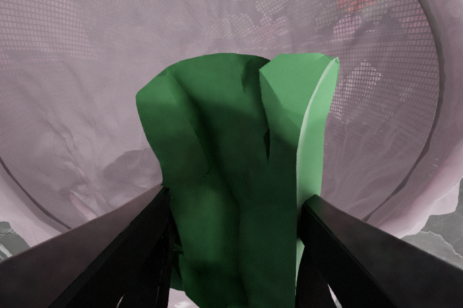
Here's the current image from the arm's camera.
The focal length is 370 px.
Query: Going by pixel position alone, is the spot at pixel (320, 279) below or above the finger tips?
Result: In the frame, the spot at pixel (320, 279) is below the finger tips.
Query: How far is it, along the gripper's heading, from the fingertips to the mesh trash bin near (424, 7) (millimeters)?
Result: In the pointing direction, the distance still to close between the jaws and the mesh trash bin near (424, 7) is 128 millimeters.
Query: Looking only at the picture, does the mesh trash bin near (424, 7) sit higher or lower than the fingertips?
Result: The mesh trash bin near (424, 7) is higher in the picture.
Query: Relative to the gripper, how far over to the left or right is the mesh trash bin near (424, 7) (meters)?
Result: Measured sideways from the fingers, the position of the mesh trash bin near (424, 7) is 0.111 meters right.
